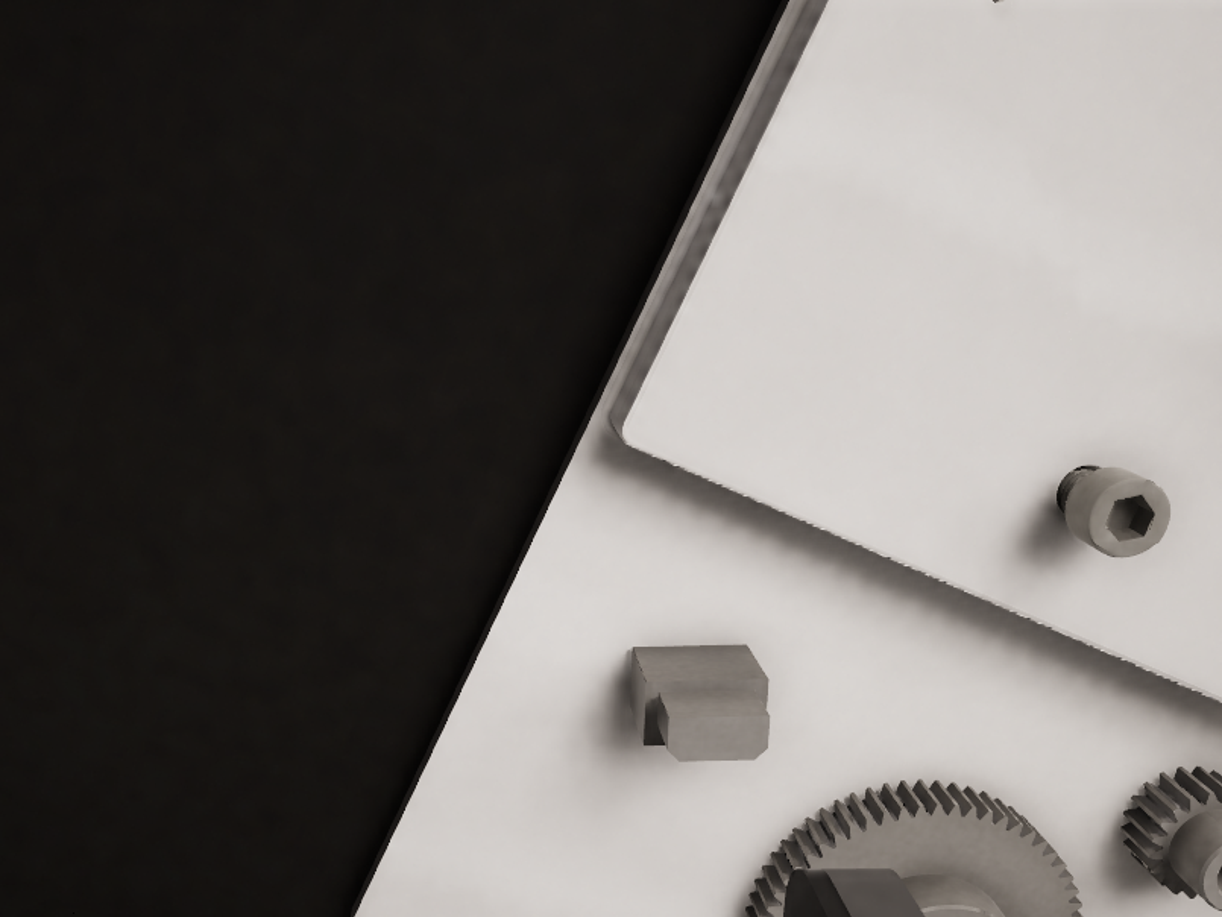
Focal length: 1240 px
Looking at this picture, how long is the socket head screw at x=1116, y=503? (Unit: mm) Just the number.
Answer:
18
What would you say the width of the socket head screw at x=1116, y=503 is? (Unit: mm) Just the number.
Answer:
13
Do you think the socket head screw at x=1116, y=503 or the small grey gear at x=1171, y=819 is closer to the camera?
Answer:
socket head screw
